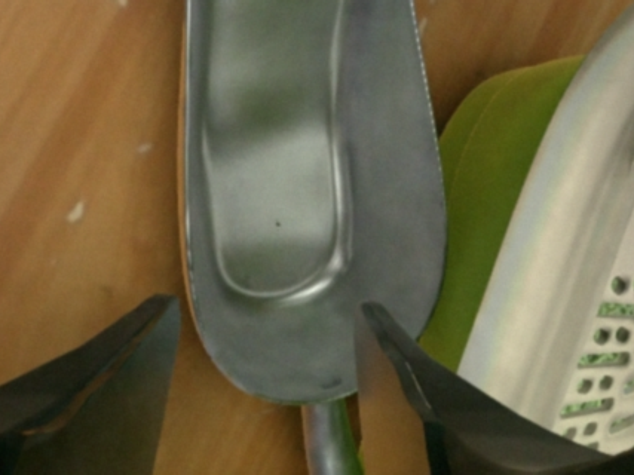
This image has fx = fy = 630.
Can you tell if the spot at (547, 186) is closer to the camera than the spot at (128, 398)? -> No.
What's the as-the-crow-flies distance from the spot at (57, 46) to the spot at (593, 422)? -> 17.1 centimetres.
Give the depth of the spot at (355, 254) relative to the camera. -> 21.6 centimetres.
I need to know if the spot at (593, 422) is closer than 30 centimetres to the camera. -> Yes.
Where along the depth axis is the spot at (11, 441), counting from the camera? -> 6.7 centimetres.
Less than 8 centimetres between the lens and the spot at (94, 152)? -> No.
is the spot at (57, 46) further away than 30 centimetres from cam -> No.
